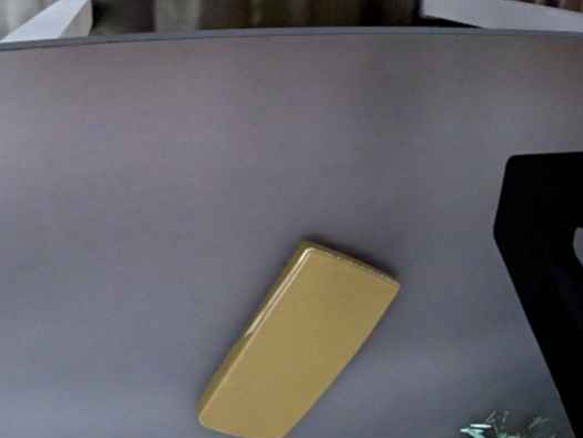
Find which of the spot at (x=463, y=314) and the spot at (x=250, y=181) lies farther from the camera. Return JSON.
Answer:
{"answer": "spot at (x=463, y=314)"}
which is nearer, the spot at (x=381, y=430) or the spot at (x=60, y=371)
Return JSON.
Answer:
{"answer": "spot at (x=60, y=371)"}
The flat golden rectangular block near (x=269, y=300): less than 20 centimetres from camera? Return JSON.
Answer:
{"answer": false}
